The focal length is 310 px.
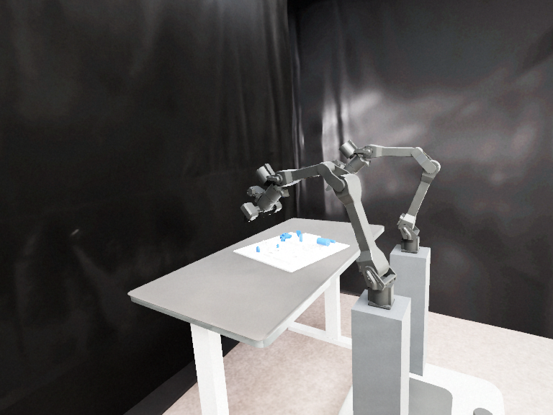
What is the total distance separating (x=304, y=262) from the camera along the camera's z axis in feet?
4.153

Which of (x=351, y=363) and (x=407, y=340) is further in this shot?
(x=351, y=363)

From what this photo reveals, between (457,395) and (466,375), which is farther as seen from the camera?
(466,375)

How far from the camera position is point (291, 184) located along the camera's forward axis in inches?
43.21

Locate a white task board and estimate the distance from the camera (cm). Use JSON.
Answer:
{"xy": [285, 259], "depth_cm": 129.7}

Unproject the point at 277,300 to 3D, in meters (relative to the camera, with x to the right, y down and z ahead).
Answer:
(0.003, 0.293, 0.986)

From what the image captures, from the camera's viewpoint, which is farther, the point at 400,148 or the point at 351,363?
the point at 351,363

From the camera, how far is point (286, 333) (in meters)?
2.112

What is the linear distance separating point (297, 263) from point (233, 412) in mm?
852

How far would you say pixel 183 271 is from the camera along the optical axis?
1267mm

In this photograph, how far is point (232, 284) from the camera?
1123 millimetres

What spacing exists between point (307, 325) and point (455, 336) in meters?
0.934

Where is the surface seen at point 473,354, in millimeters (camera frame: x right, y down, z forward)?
(1132, 846, 1790)

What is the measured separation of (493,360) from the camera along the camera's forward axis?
1735mm

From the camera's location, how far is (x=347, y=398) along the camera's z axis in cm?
126.8

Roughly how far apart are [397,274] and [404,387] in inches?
19.14

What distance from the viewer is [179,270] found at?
1.285 meters

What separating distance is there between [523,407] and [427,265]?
857 millimetres
